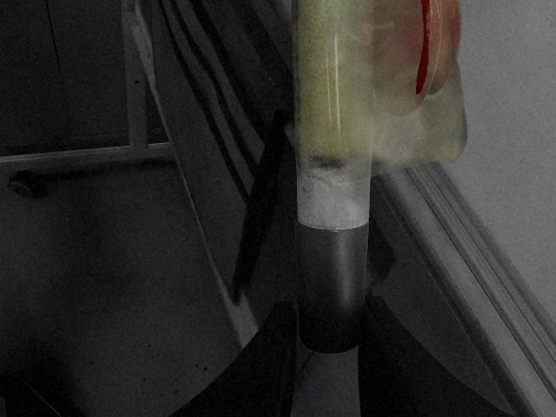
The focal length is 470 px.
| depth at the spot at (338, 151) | 9.1cm |
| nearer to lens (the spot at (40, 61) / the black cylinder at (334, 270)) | the black cylinder at (334, 270) |
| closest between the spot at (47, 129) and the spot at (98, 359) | the spot at (98, 359) |
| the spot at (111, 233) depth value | 110.7cm |
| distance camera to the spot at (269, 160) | 37.2cm |
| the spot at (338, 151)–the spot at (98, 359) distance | 95.1cm |
